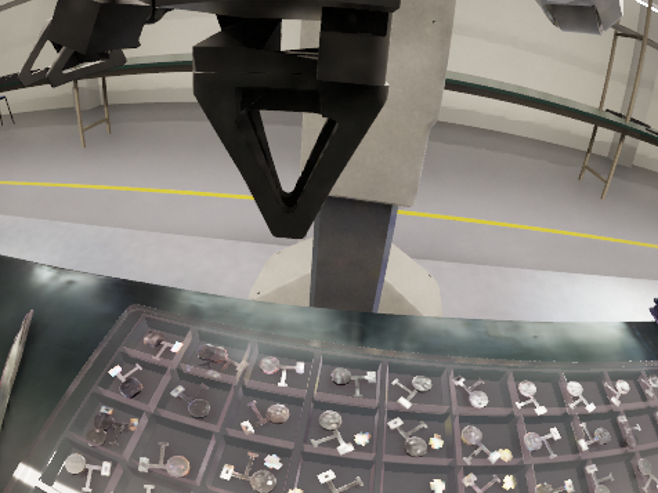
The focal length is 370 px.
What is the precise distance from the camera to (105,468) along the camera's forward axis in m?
0.14

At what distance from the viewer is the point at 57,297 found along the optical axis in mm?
249

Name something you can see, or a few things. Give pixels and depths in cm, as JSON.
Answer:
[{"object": "gridded tray", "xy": [67, 423], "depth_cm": 15.2}, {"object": "steel tweezers", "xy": [3, 390], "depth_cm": 16.0}]

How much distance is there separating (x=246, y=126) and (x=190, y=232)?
1746 millimetres

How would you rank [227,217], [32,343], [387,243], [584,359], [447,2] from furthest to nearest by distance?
[227,217], [387,243], [447,2], [584,359], [32,343]

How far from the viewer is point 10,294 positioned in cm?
24.0

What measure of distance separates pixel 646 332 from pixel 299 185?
0.35m

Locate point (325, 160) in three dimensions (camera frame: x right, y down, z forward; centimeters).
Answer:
(-0.1, -3.2, 13.5)

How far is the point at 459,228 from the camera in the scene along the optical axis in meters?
2.00

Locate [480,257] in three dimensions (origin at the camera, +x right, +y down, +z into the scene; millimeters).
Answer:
(760, 57, 1759)

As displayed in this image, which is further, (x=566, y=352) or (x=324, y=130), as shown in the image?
(x=566, y=352)

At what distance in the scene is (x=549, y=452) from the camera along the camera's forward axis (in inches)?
6.63

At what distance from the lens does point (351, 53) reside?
0.09 meters

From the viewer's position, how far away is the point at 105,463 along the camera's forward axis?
146 millimetres

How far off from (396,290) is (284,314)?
23.33 inches

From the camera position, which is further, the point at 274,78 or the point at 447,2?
the point at 447,2

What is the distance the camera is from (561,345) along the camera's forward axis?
249 millimetres

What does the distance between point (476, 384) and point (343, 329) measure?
0.10 metres
